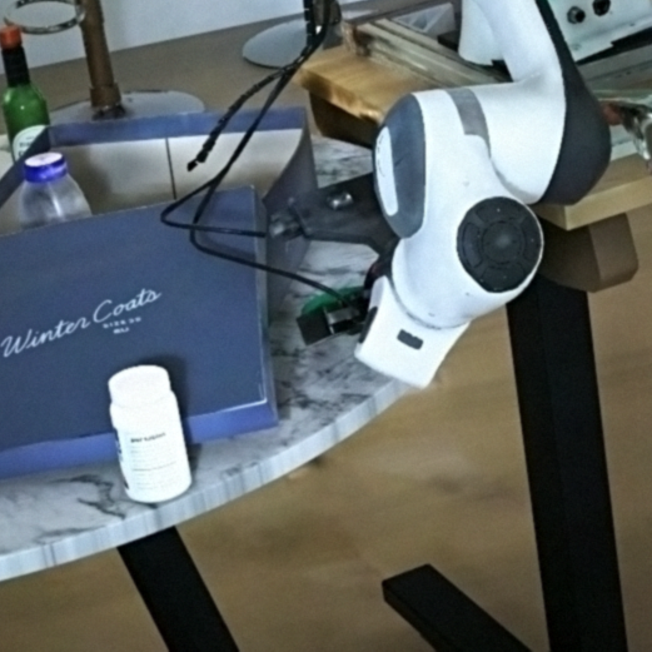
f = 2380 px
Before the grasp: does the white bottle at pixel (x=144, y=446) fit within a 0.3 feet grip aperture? yes
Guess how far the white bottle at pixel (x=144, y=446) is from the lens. 6 feet
